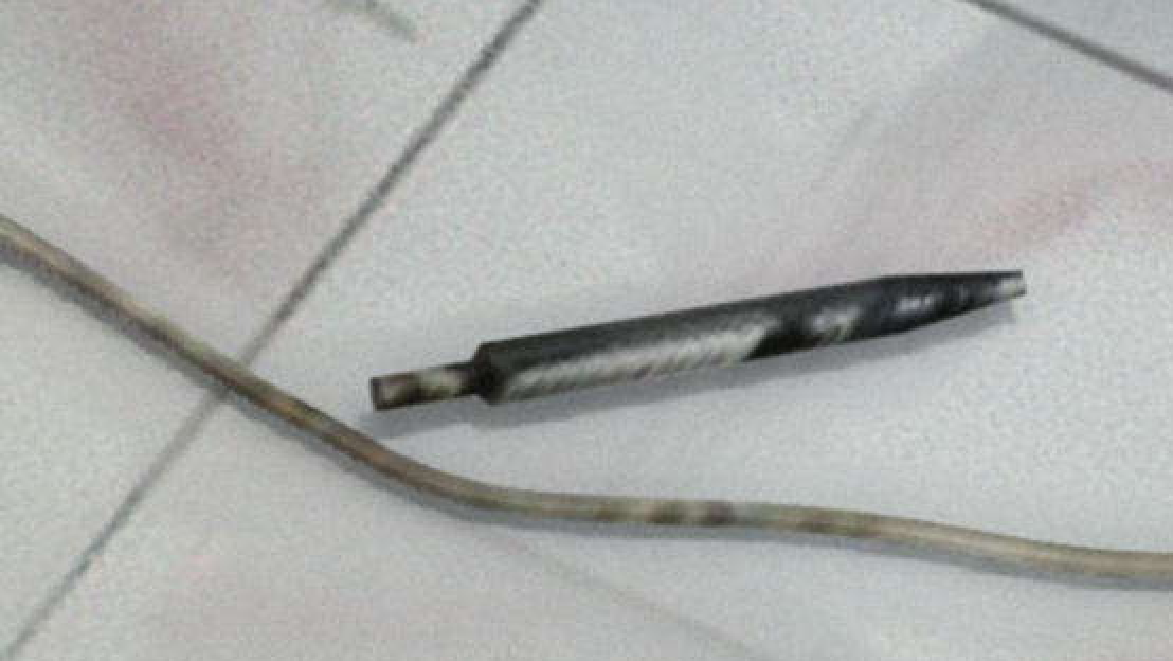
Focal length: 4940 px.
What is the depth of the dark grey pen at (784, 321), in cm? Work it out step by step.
Real span ≈ 15.5 cm
Opposite edges: (370, 396), (1024, 278)
Apparent span = √((1024 − 370)² + (396 − 278)²) = 665 px
Depth = focal length × real span ÷ apparent span = 4940 × 15.5 ÷ 665 = 115.1 cm
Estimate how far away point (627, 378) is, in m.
1.115
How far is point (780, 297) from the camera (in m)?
1.125
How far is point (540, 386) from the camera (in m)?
1.109
